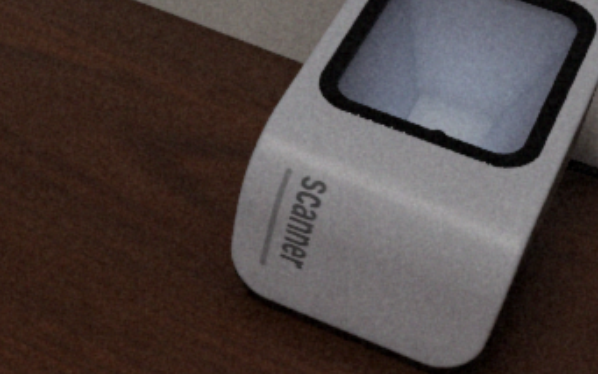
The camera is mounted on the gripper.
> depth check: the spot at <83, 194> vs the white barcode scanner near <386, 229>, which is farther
spot at <83, 194>
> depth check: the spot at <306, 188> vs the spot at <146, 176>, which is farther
spot at <146, 176>
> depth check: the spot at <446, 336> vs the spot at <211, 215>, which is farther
spot at <211, 215>
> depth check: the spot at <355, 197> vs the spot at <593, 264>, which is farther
spot at <593, 264>
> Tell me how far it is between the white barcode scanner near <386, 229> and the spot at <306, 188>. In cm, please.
2.8
